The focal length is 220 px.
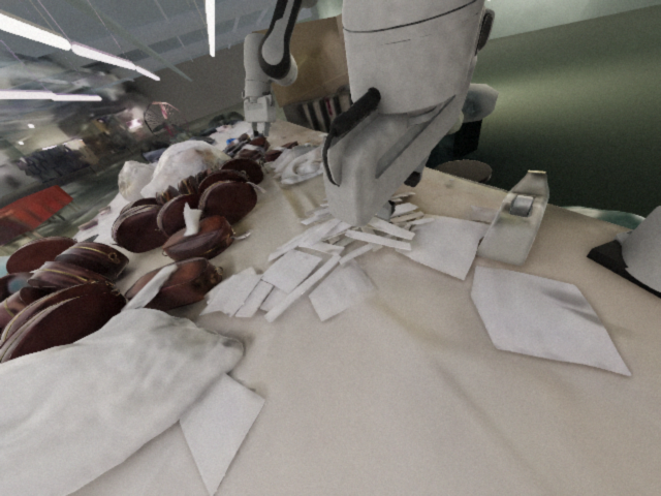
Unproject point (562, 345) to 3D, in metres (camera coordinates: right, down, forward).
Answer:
(0.336, 0.141, 0.314)

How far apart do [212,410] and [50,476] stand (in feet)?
0.680

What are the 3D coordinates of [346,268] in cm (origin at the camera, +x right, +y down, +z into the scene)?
(4.0, 5.1, 54.6)

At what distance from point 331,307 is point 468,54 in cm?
42.5

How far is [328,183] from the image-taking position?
17.5cm

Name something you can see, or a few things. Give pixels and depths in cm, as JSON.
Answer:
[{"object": "brown pouch", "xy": [169, 290], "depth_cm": 56.0}, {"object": "white sheet", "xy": [224, 417], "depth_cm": 36.4}, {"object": "paper sheet", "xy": [566, 315], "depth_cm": 33.8}]

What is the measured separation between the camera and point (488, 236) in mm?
428

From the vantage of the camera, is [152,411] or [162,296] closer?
[152,411]

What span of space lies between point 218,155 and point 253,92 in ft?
2.168

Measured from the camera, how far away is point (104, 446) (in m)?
0.323

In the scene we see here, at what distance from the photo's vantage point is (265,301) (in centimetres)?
53.5

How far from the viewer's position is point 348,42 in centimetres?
14.6

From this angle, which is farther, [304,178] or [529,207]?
[304,178]

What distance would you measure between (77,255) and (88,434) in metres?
0.693

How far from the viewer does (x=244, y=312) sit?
1.666ft

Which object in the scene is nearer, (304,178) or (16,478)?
(16,478)

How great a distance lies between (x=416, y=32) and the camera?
12.1 centimetres

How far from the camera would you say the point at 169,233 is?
2.656 ft
